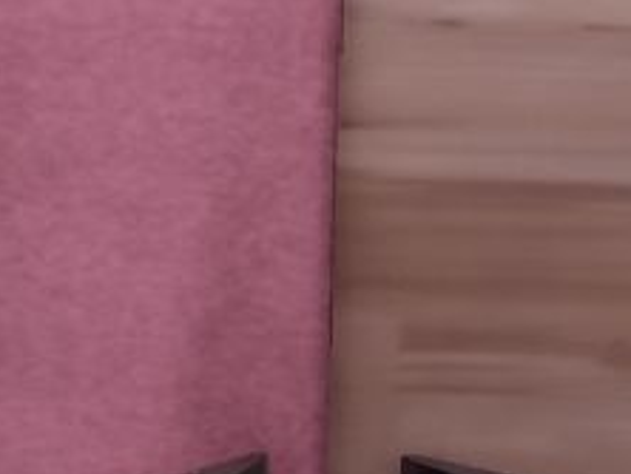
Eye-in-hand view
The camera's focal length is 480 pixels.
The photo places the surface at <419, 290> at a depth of 0.132 metres.
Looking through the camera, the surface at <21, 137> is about 0.121 metres away.
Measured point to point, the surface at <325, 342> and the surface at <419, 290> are 0.029 metres apart.
